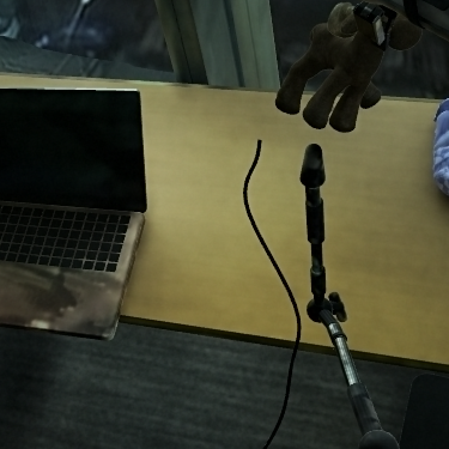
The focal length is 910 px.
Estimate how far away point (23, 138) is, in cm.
145.9
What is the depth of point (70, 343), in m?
2.233
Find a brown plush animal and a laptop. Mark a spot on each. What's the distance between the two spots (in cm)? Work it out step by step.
Brown plush animal: at (353, 47), depth ≈ 116.7 cm
Laptop: at (54, 201), depth ≈ 150.7 cm
Offset in the image plane ≈ 45.2 cm
Depth offset = 150.7 - 116.7 = 34.0 cm
Straight-line distance = sqrt(offset in the image plane^2 + depth offset^2) = sqrt(45.2^2 + 34.0^2) = 56.6 cm
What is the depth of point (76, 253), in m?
1.441
